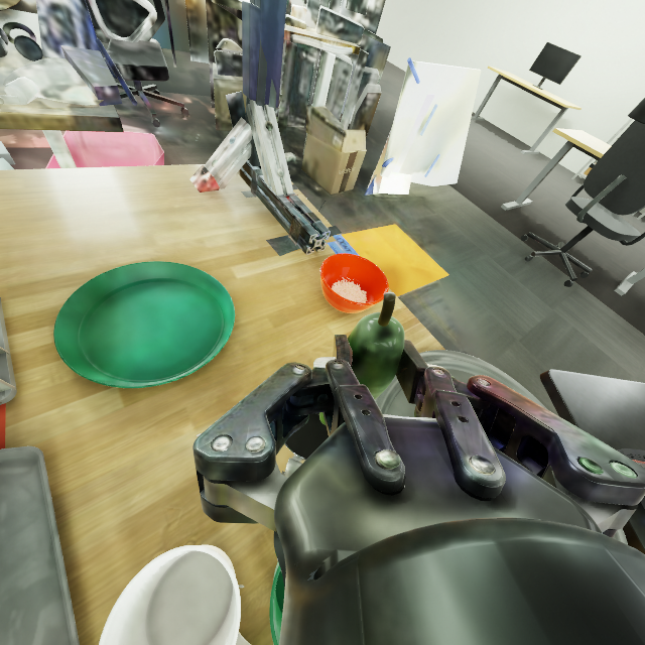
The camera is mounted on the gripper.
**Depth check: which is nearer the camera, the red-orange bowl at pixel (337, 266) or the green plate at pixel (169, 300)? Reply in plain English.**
For the red-orange bowl at pixel (337, 266) versus the green plate at pixel (169, 300), closer to the camera is the green plate.

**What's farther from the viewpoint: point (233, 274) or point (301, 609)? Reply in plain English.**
When point (233, 274) and point (301, 609) are compared by camera distance, the farther is point (233, 274).

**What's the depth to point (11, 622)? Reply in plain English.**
From where the picture was taken, point (11, 622) is about 17.7 centimetres away.

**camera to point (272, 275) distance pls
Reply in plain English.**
Looking through the camera, point (272, 275) is about 44.4 centimetres away.

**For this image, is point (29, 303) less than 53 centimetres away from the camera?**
yes

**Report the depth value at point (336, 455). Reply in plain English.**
The estimated depth of point (336, 455) from the camera is 8.1 centimetres.

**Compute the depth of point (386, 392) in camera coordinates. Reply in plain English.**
The picture puts point (386, 392) at a depth of 36.0 centimetres.

